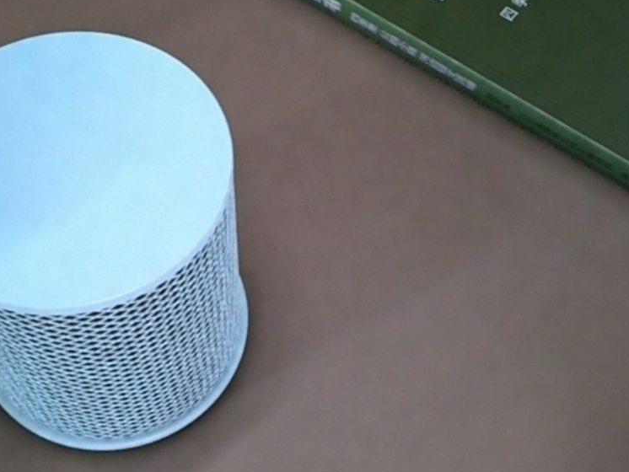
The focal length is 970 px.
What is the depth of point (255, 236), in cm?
34.7
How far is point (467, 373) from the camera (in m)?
0.322
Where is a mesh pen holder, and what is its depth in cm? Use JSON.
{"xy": [111, 182], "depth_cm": 24.1}
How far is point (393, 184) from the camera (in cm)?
35.7
